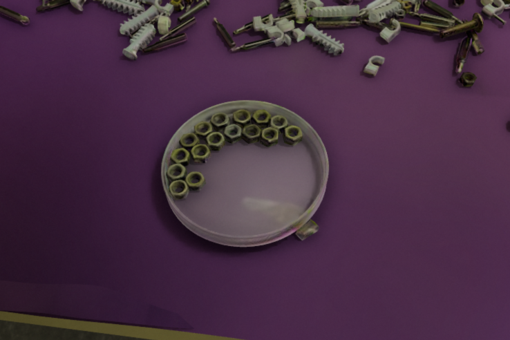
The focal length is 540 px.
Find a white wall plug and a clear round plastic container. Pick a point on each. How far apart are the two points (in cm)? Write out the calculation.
White wall plug: pixel (139, 39), depth ≈ 34.9 cm
Clear round plastic container: pixel (268, 210), depth ≈ 28.6 cm
Gap in the image plane ≈ 13.7 cm
Depth gap = 34.9 − 28.6 = 6.3 cm
Straight-line distance = √(gap in the image plane² + depth gap²) = √(13.7² + 6.3²) = 15.1 cm
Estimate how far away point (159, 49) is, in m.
0.350
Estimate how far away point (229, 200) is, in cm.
29.1
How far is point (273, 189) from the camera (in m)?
0.292
